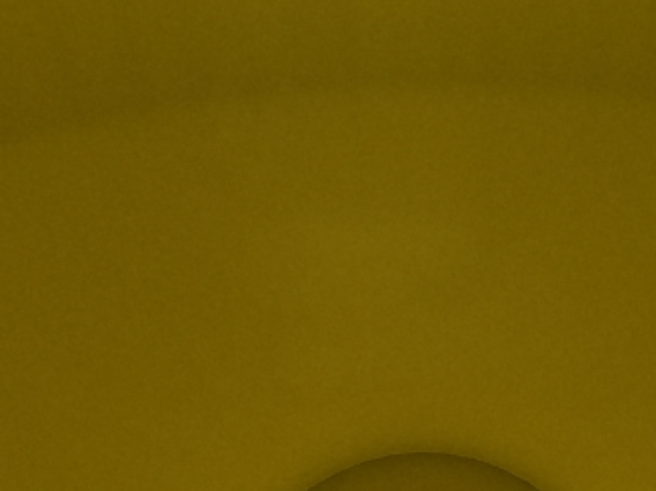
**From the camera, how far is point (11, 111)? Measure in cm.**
about 4 centimetres

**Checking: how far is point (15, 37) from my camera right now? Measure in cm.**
about 4 centimetres

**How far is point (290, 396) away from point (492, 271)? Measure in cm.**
about 4 centimetres

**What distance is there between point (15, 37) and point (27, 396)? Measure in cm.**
about 3 centimetres

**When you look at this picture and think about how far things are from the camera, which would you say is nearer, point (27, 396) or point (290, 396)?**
point (27, 396)

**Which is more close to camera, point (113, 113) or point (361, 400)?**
point (113, 113)

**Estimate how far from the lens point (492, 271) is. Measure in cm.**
about 6 centimetres

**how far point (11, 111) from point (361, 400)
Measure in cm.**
about 6 centimetres

